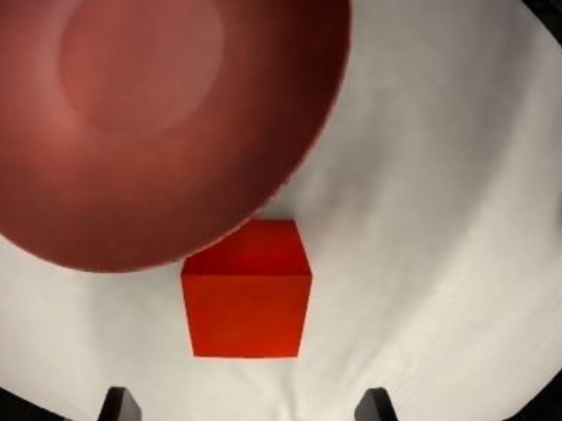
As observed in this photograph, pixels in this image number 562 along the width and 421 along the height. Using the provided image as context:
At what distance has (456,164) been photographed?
0.16 metres

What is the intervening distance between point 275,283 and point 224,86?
9.2 cm

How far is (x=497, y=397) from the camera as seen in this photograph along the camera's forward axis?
35.7cm

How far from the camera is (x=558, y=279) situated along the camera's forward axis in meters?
0.23

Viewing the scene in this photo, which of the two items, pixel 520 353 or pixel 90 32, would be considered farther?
pixel 520 353

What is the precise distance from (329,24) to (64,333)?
0.931 ft

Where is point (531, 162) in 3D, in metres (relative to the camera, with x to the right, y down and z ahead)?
(0.197, -0.040, 0.165)

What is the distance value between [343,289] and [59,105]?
20.8 cm

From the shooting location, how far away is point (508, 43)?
129mm

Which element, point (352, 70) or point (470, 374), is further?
point (470, 374)

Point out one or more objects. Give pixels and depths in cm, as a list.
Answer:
- red cube (265, 273): 11.4 cm

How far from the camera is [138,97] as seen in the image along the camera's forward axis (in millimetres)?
122

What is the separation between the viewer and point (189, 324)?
12.0cm

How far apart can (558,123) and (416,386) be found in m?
0.30

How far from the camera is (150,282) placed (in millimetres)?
171

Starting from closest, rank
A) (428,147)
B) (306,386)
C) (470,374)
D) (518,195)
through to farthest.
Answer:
(428,147)
(518,195)
(306,386)
(470,374)

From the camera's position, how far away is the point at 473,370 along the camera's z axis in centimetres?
27.7

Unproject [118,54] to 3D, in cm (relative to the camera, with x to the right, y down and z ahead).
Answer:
(-7.7, -7.8, 11.2)
